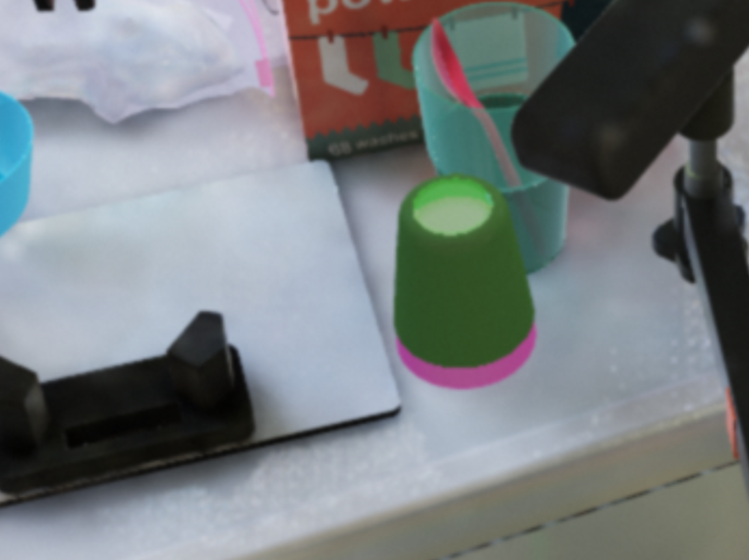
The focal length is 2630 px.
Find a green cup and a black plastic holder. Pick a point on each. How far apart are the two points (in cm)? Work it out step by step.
Green cup: at (468, 221), depth ≈ 136.4 cm
Black plastic holder: at (85, 401), depth ≈ 138.7 cm
Offset in the image plane ≈ 22.5 cm
Depth offset = 138.7 - 136.4 = 2.3 cm
Total distance = sqrt(offset in the image plane^2 + depth offset^2) = sqrt(22.5^2 + 2.3^2) = 22.6 cm
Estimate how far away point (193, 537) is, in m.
1.351
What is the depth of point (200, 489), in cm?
137.2
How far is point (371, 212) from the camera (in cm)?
151.1
